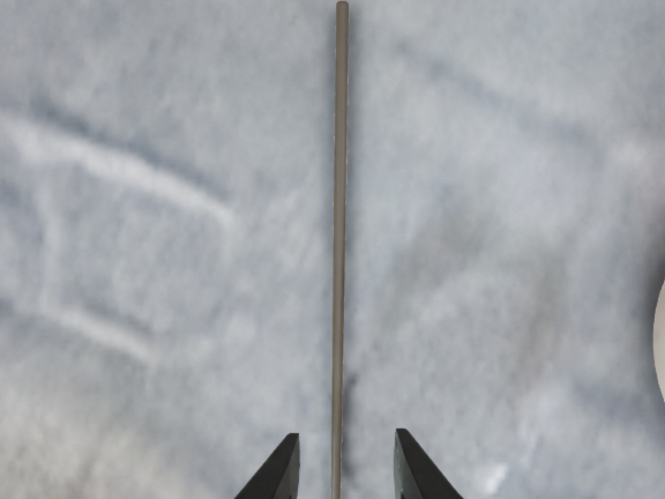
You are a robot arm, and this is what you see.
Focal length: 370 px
Query: What depth would a depth sensor at the camera report for the chopstick at column 337, row 149? Round it.
Result: The camera is 16 cm from the chopstick at column 337, row 149.
Query: Check whether the distance from the camera to the spot at column 114, row 161 is below 7.7 cm. Reply YES or NO.
Result: NO.
Query: Let me know the depth of the spot at column 438, row 177. Round it.
Result: Looks like 16 cm.
